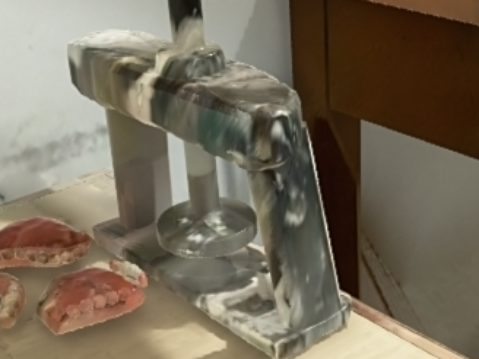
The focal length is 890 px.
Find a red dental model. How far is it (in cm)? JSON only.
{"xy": [40, 235], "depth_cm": 53.9}
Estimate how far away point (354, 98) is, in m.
0.766
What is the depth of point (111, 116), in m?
0.520
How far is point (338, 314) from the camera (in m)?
0.478
